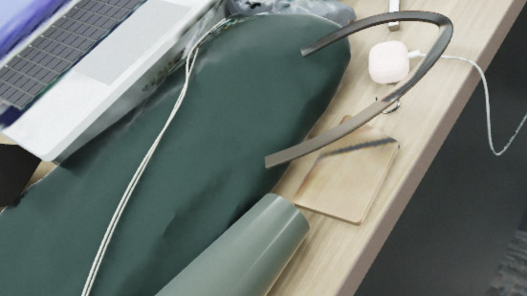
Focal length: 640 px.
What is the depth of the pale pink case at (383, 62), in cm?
75.2
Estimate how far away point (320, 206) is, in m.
0.651
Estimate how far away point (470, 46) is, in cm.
74.7
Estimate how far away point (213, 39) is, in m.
0.769
